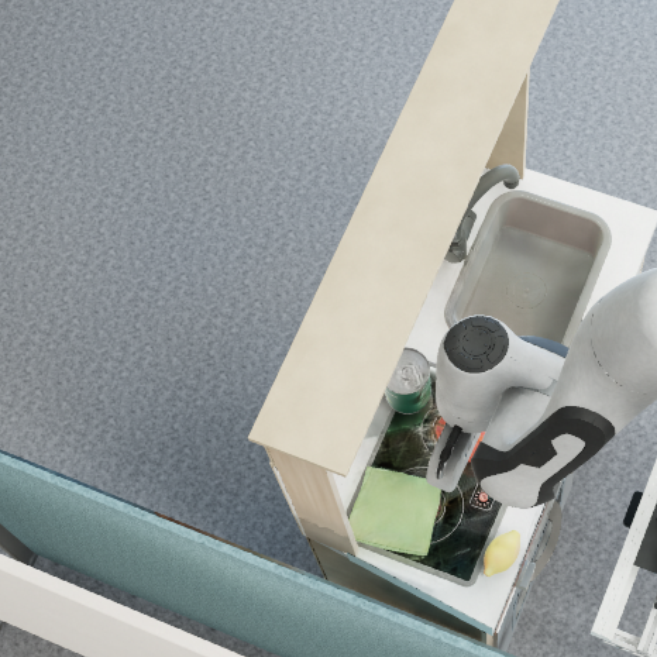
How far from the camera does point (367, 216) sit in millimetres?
1585

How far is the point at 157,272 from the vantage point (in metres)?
2.803

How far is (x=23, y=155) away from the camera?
2946 millimetres

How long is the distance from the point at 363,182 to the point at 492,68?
1.197 metres

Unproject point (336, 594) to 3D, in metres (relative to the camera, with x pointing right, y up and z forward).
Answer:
(0.010, -0.327, 1.728)

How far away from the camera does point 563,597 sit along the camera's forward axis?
2458 millimetres

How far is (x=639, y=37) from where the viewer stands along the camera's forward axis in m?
2.904

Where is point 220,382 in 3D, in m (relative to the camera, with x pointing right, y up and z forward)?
(-0.204, -0.104, 2.694)

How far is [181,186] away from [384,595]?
44.43 inches

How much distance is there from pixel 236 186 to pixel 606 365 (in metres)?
1.643

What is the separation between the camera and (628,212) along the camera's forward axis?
6.675ft

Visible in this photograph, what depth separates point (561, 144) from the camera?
2823mm

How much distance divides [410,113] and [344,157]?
1.237 meters

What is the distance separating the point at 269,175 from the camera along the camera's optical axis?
2.865 m

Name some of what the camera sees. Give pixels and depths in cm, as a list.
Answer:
- green folded cloth (385, 511): 187.2 cm
